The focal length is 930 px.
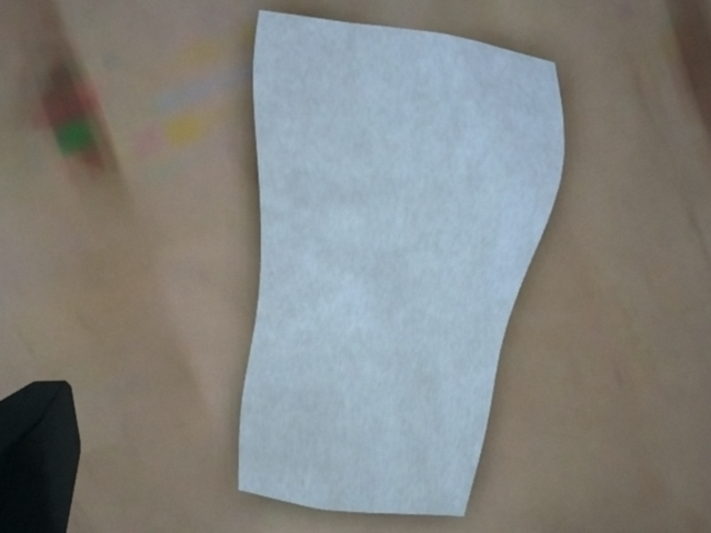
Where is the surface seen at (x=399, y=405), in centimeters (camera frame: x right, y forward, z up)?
(0.9, 20.0, -3.0)

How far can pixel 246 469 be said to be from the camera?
193 millimetres

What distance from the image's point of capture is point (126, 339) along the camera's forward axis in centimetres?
20.1

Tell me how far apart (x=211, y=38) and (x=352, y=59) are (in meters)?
0.03

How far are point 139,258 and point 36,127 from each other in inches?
1.39

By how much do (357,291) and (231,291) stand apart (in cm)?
2.7

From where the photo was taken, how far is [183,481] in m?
0.20

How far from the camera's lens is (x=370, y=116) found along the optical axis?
0.639 feet

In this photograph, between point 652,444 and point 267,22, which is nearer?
point 267,22

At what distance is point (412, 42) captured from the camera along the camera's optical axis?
19.7 cm

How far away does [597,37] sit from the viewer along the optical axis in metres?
0.20

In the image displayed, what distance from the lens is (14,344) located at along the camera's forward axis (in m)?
0.20

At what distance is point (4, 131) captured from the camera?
0.20 meters

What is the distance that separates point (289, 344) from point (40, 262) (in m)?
0.06

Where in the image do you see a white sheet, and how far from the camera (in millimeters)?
[412, 229], 197 millimeters

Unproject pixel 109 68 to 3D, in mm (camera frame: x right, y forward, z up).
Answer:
(-52, 196, 42)
